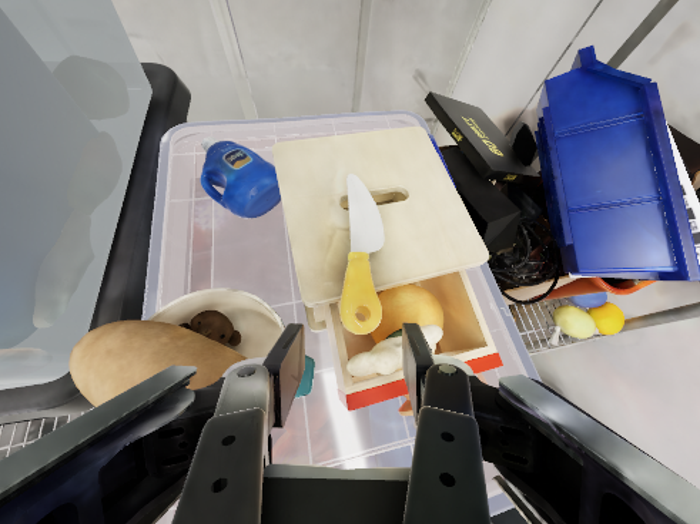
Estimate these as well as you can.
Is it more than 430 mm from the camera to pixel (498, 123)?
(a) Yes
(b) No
a
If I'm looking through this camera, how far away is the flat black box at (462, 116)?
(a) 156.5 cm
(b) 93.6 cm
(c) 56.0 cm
c
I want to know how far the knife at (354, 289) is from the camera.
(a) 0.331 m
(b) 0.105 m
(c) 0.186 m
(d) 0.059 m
c
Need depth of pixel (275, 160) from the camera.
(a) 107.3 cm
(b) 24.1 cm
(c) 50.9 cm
b
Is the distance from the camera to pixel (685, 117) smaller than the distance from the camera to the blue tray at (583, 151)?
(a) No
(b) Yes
a
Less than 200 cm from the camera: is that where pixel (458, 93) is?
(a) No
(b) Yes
b
